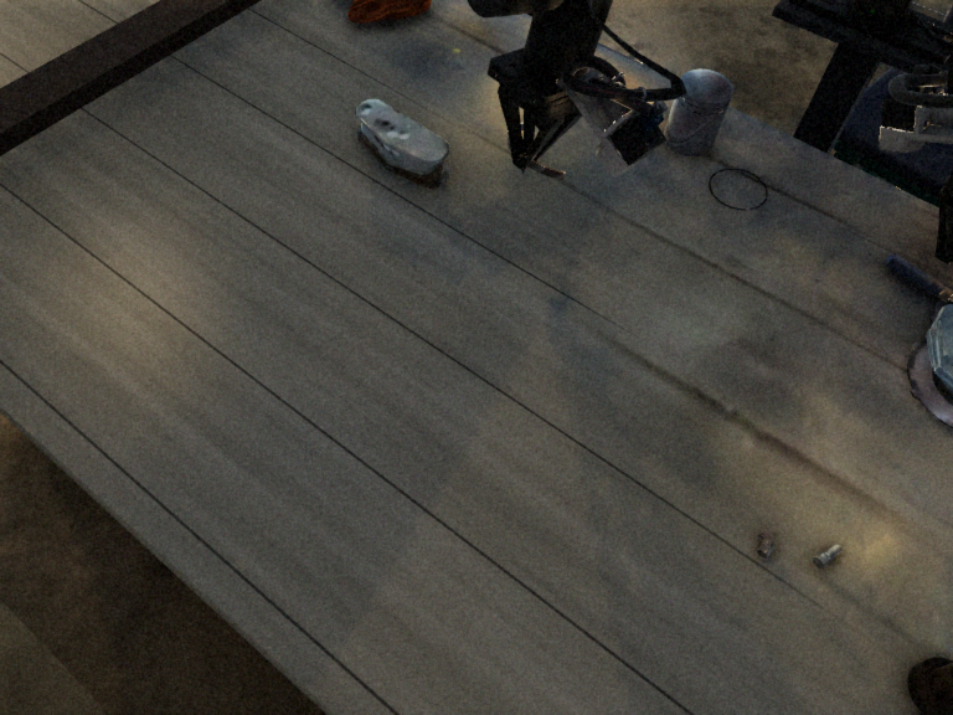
The physical length of the elongated rounded block seen at (x=376, y=117) comes to roughly 4.4 inches.
The breadth of the elongated rounded block seen at (x=376, y=117) is about 2.2 inches.
Between the elongated rounded block seen at (x=376, y=117) and the grey piston seen at (x=685, y=133), the distance is 12.4 inches.
Out of the grey piston seen at (x=685, y=133) and the clutch plate seen at (x=935, y=406), closest to the camera is the clutch plate.
